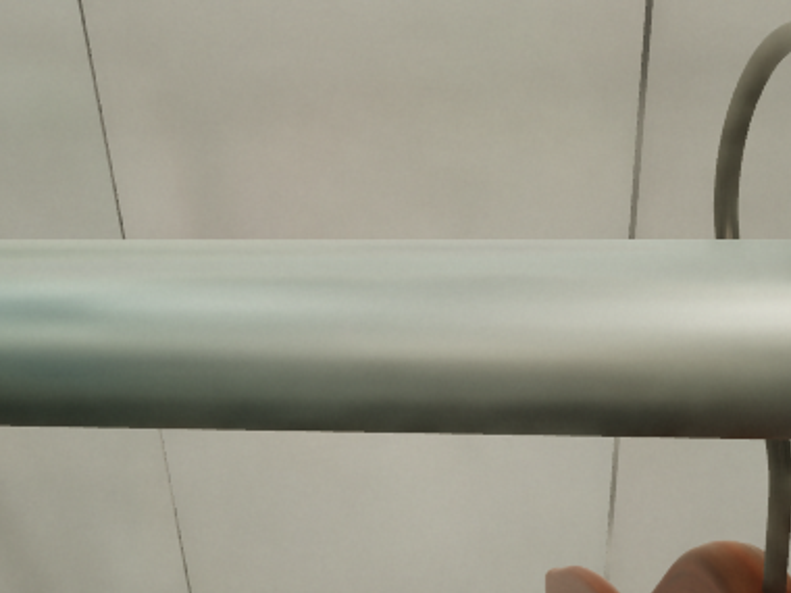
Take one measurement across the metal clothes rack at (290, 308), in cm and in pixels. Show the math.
Actual span ≈ 2.5 cm
Edges: (401, 239), (401, 432)
Span in the image = 432 - 239 = 193 px
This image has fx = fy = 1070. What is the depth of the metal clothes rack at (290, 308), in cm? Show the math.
Distance from the camera = focal length * actual span / span in the image = 1070 * 2.5 / 193 = 13.9 cm
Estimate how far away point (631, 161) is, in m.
0.75
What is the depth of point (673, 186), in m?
0.75
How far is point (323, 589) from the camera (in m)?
1.05
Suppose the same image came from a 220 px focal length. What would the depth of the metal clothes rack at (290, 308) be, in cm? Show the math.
Distance from the camera = focal length * actual span / span in the image = 220 * 2.5 / 193 = 2.8 cm
